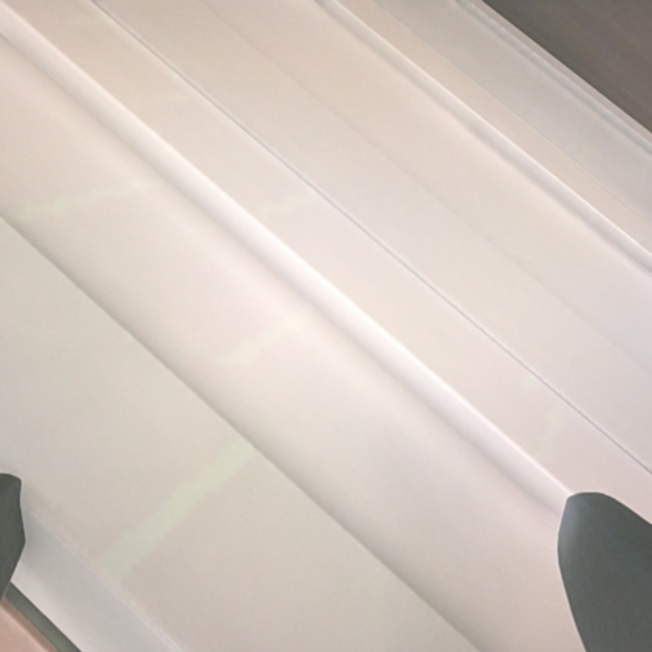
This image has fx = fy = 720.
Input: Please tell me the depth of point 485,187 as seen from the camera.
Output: 34.5 centimeters.
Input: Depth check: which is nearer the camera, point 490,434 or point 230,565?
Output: Point 230,565.
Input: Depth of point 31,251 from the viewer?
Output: 14.0 centimeters.
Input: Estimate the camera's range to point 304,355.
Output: 17.7 centimeters.
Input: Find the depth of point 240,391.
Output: 15.6 centimeters.
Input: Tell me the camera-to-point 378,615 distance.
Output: 12.3 centimeters.
